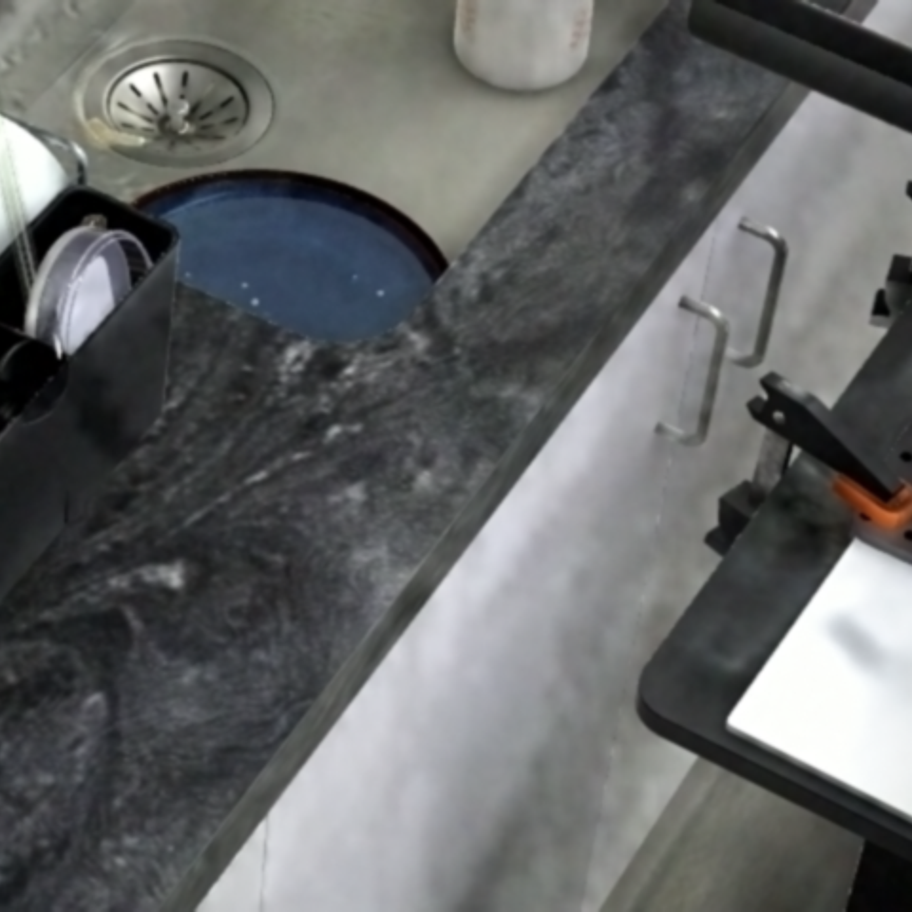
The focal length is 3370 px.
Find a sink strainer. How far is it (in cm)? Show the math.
Position in the image: (175, 101)
Edge pixels: (108, 108), (246, 108)
Size in pixels = 246 − 108 = 138 px
Actual size ≈ 8.3 cm
Distance = focal length × actual size ÷ size in pixels = 3370 × 8.3 ÷ 138 = 202.7 cm
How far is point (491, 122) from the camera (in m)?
2.020
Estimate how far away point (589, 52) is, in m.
2.067
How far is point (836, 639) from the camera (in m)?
1.721
